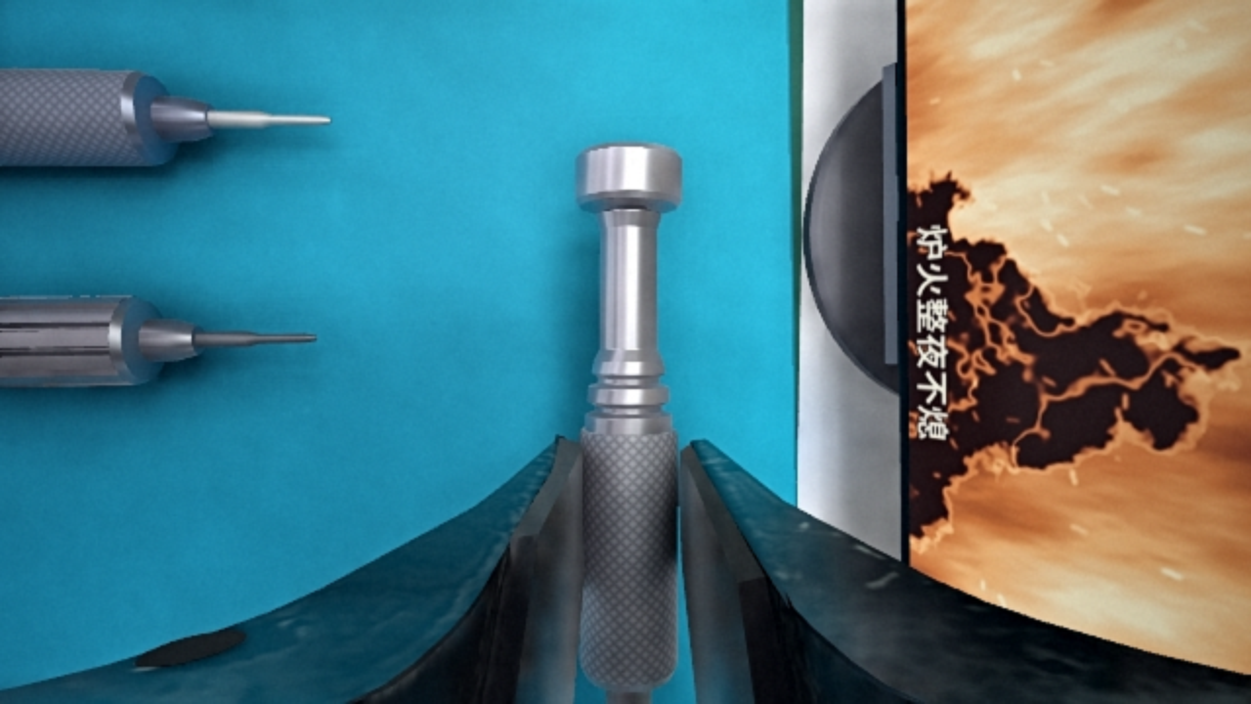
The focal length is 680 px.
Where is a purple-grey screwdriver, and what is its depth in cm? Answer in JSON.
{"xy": [43, 133], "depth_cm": 11.3}
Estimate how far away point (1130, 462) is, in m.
0.087
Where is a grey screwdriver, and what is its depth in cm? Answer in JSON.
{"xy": [616, 460], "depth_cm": 10.3}
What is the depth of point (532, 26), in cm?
13.4
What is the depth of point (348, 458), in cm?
13.5
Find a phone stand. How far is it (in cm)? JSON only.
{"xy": [864, 304], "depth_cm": 13.9}
